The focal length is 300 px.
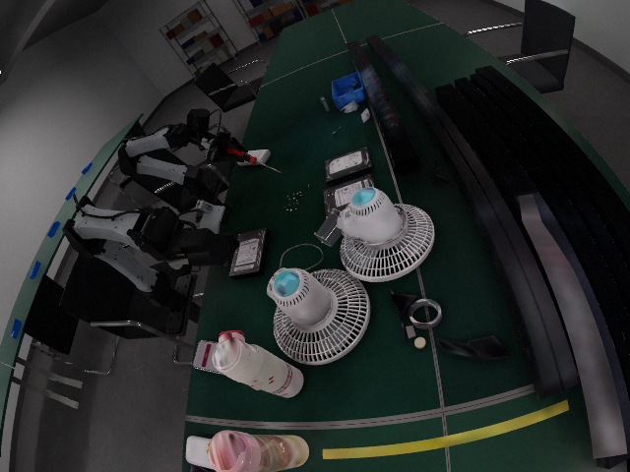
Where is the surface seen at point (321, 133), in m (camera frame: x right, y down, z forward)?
(0.024, -0.385, 1.077)

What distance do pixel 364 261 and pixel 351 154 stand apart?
1.351 ft

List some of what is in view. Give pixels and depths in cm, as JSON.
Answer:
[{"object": "black rail", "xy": [503, 234], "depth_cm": 50.8}, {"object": "white fan", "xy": [303, 305], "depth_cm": 52.0}, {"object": "chair", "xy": [42, 320], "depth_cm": 143.9}]

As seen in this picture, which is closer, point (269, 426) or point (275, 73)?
point (269, 426)

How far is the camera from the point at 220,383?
2.109 feet

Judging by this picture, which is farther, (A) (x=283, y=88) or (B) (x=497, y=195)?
(A) (x=283, y=88)

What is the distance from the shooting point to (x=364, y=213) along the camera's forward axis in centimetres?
56.8

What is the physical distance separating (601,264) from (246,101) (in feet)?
9.228

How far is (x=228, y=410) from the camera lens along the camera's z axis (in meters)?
0.590

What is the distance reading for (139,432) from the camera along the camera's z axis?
145.6cm

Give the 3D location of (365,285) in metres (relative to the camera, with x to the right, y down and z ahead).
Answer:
(0.111, 0.109, 0.643)

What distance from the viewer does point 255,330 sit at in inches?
27.28

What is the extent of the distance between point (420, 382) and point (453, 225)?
35.0cm

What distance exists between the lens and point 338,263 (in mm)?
710

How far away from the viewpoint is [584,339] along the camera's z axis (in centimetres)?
32.8

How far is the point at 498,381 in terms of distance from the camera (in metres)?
0.412

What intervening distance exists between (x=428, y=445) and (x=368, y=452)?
0.108 m

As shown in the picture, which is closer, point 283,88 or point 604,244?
point 604,244
